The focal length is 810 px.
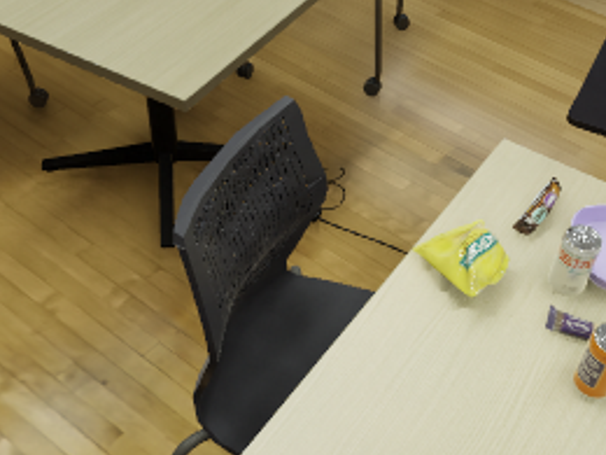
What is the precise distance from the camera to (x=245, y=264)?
1.295 metres

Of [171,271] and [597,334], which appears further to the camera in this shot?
[171,271]

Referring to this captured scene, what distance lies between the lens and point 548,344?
1158 mm

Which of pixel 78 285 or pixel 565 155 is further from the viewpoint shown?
pixel 565 155

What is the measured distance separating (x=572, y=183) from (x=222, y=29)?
2.560 feet

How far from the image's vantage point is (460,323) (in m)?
1.181

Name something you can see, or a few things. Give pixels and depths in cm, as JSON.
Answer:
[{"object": "orange soda can", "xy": [590, 376], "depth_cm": 106.3}, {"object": "yellow snack bag", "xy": [481, 260], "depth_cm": 118.3}, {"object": "drink can", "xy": [583, 239], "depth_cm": 116.7}, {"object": "dark gray chair", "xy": [245, 360], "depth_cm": 147.9}]

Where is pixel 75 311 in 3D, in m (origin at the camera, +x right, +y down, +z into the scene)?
(-0.573, 0.214, 2.081)

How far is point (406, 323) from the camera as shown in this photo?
1178mm

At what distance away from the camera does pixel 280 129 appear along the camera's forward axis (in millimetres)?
1323

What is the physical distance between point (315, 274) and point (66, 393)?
70.3cm

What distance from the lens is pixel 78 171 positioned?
246.2 cm

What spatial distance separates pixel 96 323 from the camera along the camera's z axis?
80.97 inches

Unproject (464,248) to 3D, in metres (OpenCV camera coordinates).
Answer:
(0.241, 0.032, 1.201)

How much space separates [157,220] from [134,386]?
1.841 ft

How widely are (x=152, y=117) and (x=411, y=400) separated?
4.845 ft

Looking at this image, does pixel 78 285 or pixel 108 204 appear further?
pixel 108 204

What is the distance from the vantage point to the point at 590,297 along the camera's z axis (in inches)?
48.20
